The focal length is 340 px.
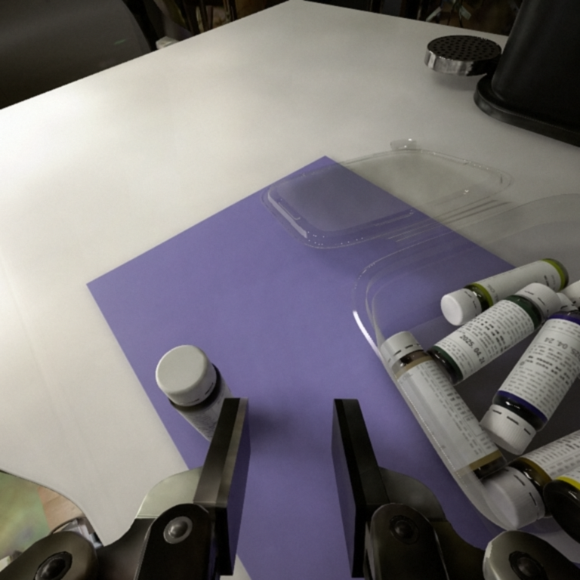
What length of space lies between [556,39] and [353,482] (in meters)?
0.438

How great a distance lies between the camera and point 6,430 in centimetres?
20.0

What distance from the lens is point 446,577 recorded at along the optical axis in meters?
0.054

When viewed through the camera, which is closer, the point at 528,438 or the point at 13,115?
the point at 528,438

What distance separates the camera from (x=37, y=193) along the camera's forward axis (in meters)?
0.345

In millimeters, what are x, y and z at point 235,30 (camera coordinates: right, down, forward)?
(-102, -482, 623)

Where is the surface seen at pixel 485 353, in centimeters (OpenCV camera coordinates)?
(10.6, 3.4, 18.1)

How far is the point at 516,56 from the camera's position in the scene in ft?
1.148

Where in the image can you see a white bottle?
(518, 393)

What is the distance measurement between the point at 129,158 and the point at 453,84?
418 millimetres

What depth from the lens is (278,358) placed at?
0.216m

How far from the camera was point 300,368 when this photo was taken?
0.211m

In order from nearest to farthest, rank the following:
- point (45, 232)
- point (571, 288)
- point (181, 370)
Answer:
1. point (181, 370)
2. point (571, 288)
3. point (45, 232)

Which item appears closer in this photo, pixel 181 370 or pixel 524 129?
pixel 181 370

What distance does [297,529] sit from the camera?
162 mm

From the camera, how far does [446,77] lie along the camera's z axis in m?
0.455

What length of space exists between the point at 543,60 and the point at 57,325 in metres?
0.497

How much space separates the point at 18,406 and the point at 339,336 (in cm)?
20.7
